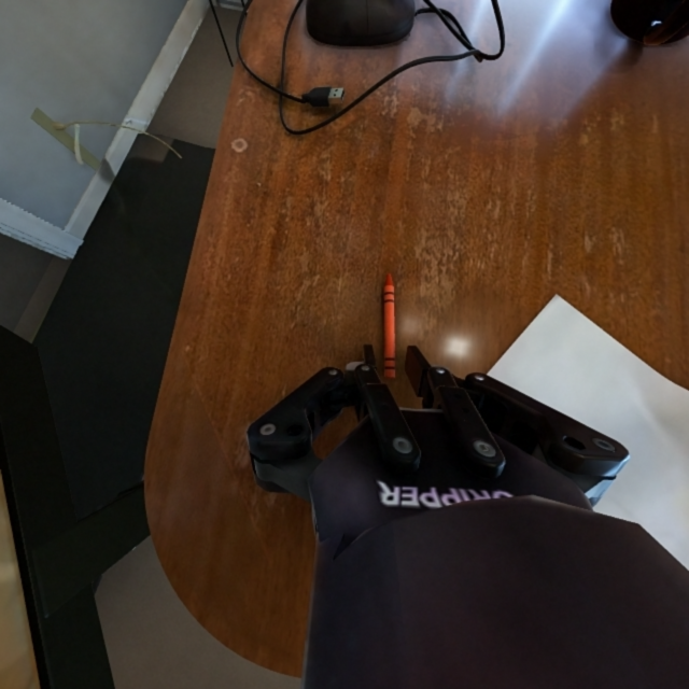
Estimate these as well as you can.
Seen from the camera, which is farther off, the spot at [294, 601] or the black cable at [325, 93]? The black cable at [325, 93].
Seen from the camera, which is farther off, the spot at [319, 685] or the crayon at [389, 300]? The crayon at [389, 300].
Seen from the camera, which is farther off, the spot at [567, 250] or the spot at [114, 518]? The spot at [114, 518].
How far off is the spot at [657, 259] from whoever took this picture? 0.182 metres.
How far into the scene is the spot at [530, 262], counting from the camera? 0.185 metres.
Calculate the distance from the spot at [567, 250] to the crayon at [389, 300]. 0.164 metres.
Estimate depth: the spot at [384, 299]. 0.178 metres.
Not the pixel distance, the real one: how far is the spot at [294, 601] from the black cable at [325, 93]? 0.418 metres.
